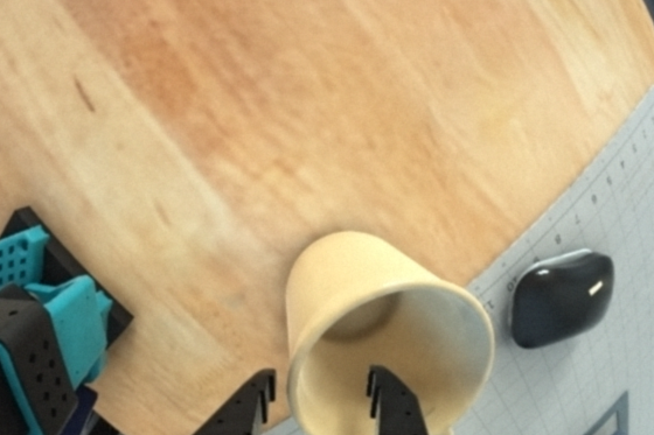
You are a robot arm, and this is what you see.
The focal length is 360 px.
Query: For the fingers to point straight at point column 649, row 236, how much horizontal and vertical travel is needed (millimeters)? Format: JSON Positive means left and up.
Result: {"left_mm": -333, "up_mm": 22}
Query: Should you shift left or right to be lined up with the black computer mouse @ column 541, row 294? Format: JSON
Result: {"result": "right"}
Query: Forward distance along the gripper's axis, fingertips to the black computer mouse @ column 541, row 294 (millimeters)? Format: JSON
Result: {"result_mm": 78}
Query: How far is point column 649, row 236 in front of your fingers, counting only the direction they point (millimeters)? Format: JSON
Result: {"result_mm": 117}
